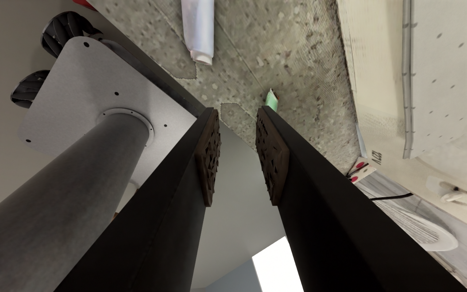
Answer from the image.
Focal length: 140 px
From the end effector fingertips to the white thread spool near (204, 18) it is 8.3 cm.
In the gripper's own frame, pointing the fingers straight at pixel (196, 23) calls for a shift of 2.8 cm left and 5.8 cm up.
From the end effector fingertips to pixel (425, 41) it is 11.3 cm.
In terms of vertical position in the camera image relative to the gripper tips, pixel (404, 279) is further down.
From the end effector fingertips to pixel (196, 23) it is 8.1 cm.
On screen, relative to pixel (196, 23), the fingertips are lower.
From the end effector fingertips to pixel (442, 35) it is 12.1 cm.
